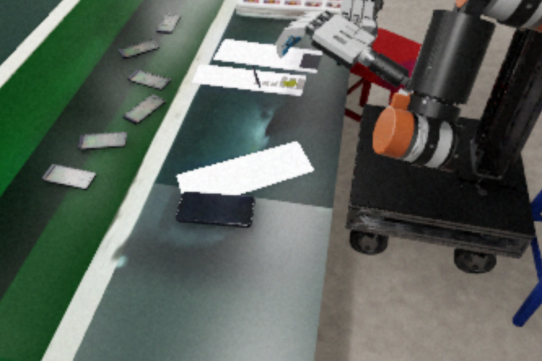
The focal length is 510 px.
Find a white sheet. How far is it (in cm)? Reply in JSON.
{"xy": [271, 80], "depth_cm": 145.7}
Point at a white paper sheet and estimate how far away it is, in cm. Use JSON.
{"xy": [280, 168], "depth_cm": 121.3}
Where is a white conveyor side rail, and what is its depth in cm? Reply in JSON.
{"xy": [181, 103], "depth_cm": 138.8}
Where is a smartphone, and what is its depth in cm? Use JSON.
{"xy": [241, 205], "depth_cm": 111.8}
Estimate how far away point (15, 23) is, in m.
1.69
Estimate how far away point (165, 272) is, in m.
1.01
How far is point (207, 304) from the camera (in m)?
0.96
